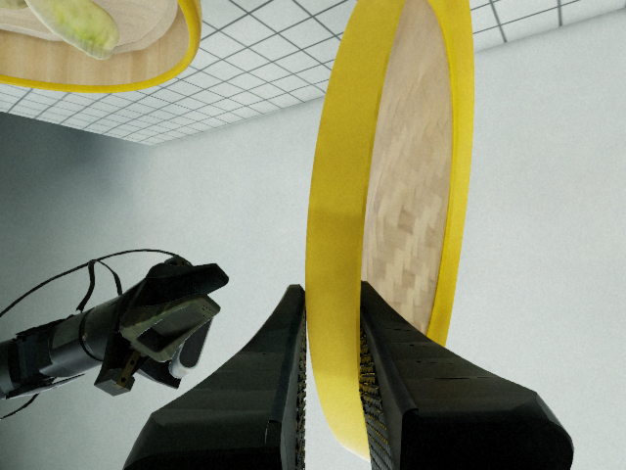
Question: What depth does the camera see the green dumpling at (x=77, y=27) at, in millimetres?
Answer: Somewhere near 221mm.

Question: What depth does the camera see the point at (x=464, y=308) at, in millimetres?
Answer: Somewhere near 382mm.

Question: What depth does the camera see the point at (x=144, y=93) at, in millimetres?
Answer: Somewhere near 519mm.

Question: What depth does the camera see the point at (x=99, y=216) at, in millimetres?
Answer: Somewhere near 1096mm.

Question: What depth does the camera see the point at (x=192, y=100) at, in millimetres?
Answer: Somewhere near 542mm.

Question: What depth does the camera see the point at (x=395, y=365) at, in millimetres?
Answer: Somewhere near 64mm.

